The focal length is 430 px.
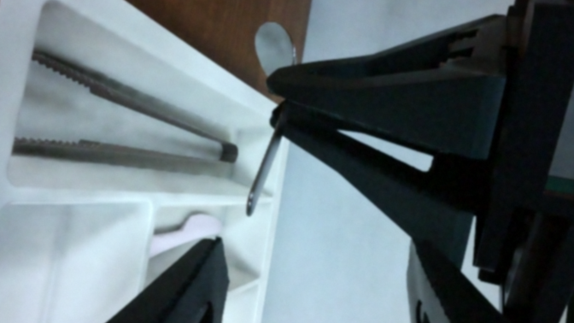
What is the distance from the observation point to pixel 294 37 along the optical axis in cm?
58.4

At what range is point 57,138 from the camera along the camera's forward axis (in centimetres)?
24.5

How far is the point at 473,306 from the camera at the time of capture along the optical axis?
6.5 cm

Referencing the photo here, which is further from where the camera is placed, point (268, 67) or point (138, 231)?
point (138, 231)

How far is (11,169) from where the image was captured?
0.628 feet

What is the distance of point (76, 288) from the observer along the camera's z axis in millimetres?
255

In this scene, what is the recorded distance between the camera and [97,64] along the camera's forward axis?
248mm

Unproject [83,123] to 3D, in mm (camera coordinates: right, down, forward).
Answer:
(-118, -22, 260)

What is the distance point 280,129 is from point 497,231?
0.212ft

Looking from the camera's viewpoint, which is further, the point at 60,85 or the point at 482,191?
the point at 60,85

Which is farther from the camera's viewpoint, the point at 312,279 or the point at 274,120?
the point at 312,279

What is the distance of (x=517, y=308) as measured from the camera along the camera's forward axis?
0.12m

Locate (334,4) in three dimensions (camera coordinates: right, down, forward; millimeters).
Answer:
(71, -231, 623)

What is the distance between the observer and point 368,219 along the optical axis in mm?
582

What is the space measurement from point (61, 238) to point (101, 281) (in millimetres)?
33

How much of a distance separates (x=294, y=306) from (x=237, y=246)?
0.20 m

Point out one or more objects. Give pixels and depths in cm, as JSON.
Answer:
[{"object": "small silver spoon", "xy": [271, 45], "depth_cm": 20.5}]

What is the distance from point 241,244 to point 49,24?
0.967 feet
